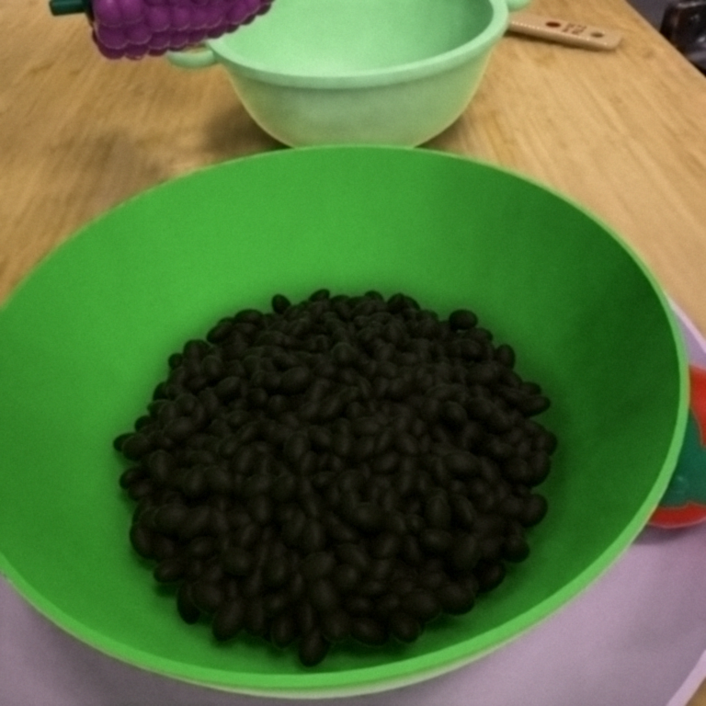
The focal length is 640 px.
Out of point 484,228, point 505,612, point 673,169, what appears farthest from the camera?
point 673,169

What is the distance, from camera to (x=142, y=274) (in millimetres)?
194

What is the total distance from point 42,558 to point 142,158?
11.02 inches

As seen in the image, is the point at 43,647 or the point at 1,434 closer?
the point at 1,434

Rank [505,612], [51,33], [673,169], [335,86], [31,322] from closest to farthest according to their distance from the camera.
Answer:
1. [505,612]
2. [31,322]
3. [335,86]
4. [673,169]
5. [51,33]

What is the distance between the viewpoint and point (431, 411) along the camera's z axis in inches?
6.81

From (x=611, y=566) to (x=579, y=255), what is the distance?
85 millimetres

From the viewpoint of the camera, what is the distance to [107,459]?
0.177m

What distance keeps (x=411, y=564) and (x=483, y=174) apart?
0.369 ft

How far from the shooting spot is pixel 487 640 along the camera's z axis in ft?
0.310

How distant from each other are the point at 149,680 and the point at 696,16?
53.2 centimetres

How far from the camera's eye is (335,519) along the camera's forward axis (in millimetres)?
154

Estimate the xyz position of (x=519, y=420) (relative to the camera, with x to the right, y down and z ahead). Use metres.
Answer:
(0.045, 0.018, 0.173)

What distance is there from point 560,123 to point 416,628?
0.995 feet

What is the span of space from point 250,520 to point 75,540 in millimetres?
40

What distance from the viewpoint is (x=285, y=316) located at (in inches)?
8.23

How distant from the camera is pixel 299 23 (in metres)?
0.390

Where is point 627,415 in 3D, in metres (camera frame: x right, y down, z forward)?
(0.064, 0.014, 0.147)

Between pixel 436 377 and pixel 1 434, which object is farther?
pixel 436 377

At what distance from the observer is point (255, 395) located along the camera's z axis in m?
0.182

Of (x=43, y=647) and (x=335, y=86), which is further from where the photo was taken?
(x=335, y=86)

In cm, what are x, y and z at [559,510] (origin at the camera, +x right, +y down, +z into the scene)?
(5.2, 3.9, 15.9)

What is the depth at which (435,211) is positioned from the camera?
0.203 metres
